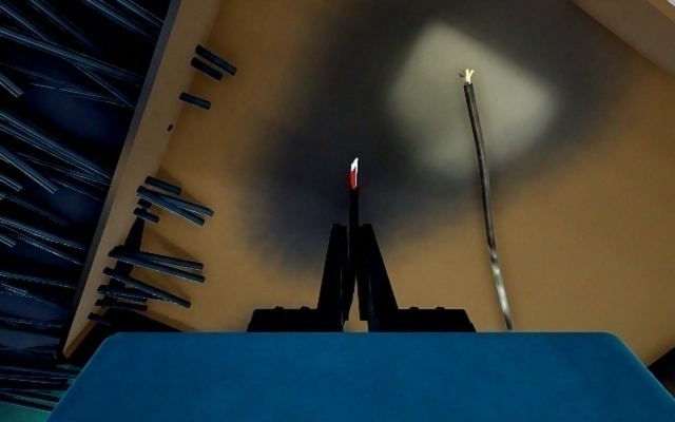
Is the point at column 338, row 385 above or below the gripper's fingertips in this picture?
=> In the picture, the point at column 338, row 385 is below the gripper's fingertips.
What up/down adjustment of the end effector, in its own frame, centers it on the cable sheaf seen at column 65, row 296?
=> Around 3.7 cm down, I think.
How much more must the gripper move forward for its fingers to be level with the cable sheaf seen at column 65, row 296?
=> Looks like 0.8 cm.
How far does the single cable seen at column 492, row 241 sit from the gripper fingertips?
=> My estimate: 8.7 cm.
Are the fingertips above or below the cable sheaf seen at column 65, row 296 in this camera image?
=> In the camera image, the fingertips are above the cable sheaf seen at column 65, row 296.
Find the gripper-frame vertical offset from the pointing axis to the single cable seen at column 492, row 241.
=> It's 1.4 cm down.
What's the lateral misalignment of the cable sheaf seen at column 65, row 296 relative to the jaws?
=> Looks like 15.5 cm to the left.
